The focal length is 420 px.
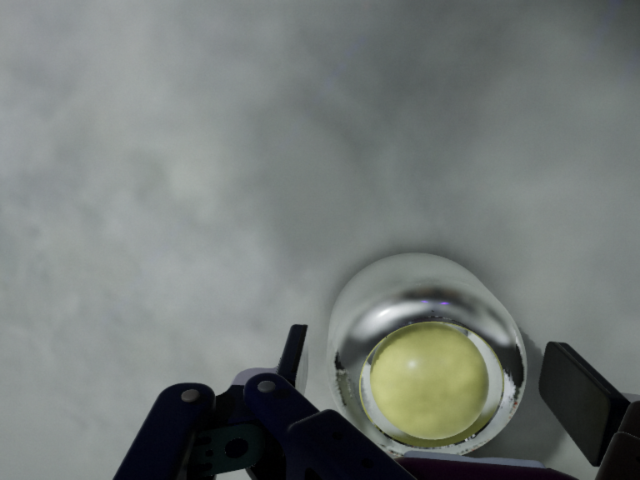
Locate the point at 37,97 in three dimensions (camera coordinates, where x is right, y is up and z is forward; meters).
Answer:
(-0.122, 0.062, 0.181)

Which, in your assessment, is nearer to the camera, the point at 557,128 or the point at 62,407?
the point at 557,128

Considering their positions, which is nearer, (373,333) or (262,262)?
(373,333)

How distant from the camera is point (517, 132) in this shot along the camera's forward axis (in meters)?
0.173

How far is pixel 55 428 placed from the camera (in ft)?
0.721

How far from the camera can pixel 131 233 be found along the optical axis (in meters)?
0.193

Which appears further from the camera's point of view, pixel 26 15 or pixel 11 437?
pixel 11 437

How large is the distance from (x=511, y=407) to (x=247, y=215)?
0.128 meters

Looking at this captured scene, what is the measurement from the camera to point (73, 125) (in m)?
0.183

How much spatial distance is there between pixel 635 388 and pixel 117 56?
27.3cm

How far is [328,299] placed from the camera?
194 mm

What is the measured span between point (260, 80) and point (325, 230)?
6.9cm

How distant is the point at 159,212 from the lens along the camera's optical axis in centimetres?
19.0

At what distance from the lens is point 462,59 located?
16.8cm

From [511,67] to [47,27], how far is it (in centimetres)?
19.0

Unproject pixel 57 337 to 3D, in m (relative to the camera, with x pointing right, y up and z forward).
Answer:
(-0.129, -0.048, 0.207)

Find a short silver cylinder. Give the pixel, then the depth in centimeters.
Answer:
[426, 387], 13.7 centimeters

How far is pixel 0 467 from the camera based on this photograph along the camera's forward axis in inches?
8.97
